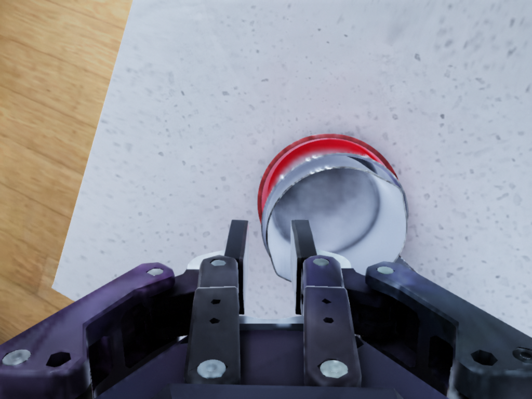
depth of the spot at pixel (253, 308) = 28.6 centimetres
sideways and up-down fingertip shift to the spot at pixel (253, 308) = left: 0.8 centimetres; down: 6.6 centimetres
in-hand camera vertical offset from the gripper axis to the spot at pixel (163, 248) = down: 4.2 centimetres
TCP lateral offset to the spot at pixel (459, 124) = right: 8.9 centimetres
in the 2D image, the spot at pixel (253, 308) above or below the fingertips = below
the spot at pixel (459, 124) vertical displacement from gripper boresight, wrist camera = up: 3.9 centimetres
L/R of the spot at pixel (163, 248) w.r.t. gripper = left
